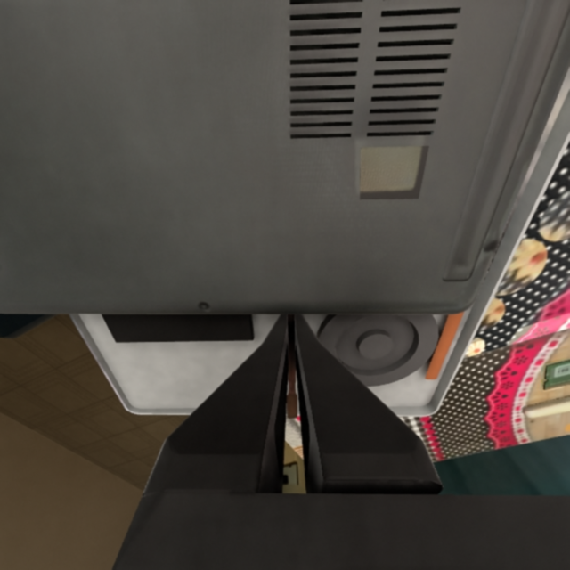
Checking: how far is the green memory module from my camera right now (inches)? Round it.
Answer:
7
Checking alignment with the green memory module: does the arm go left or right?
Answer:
right
